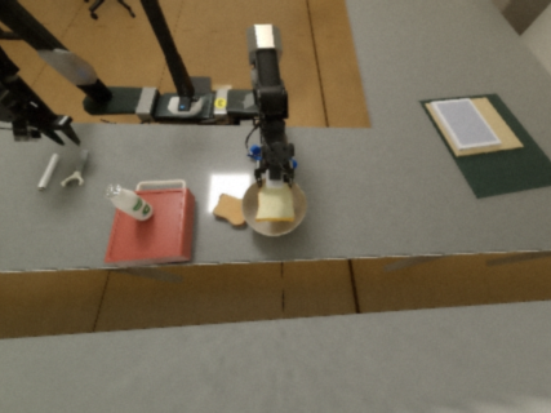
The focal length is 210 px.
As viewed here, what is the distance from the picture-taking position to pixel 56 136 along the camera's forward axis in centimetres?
73.9

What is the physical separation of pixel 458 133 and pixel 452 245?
0.502 m

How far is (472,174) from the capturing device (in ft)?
2.606

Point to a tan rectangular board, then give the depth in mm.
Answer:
[483,109], 928 mm

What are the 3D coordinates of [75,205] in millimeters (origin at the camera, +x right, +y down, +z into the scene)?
(-640, -2, 747)

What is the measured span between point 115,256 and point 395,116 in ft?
3.745

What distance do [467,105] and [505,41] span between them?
0.752m

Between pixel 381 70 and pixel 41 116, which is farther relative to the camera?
pixel 381 70

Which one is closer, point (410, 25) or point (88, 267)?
point (88, 267)

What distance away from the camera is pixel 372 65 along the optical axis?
1.061 meters

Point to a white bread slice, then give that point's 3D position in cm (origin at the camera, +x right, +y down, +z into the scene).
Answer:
(274, 200), at (-0.1, -1.7, 62.2)

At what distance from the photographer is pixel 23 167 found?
806mm

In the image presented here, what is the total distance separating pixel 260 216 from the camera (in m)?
0.598

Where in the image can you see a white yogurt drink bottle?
(124, 196)

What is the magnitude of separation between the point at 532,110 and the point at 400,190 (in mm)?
895

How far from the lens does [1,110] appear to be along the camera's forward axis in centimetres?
56.3

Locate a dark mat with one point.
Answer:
[496, 165]

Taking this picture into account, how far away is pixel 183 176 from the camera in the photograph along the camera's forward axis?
2.601 ft

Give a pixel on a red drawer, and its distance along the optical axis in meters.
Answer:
[154, 241], 0.620 meters

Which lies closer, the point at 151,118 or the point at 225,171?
the point at 225,171

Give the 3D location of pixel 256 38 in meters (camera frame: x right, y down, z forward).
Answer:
(-0.039, -0.361, 0.465)

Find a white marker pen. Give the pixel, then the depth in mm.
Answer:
[40,189], 757 mm

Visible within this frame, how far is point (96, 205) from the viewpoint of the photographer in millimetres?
747
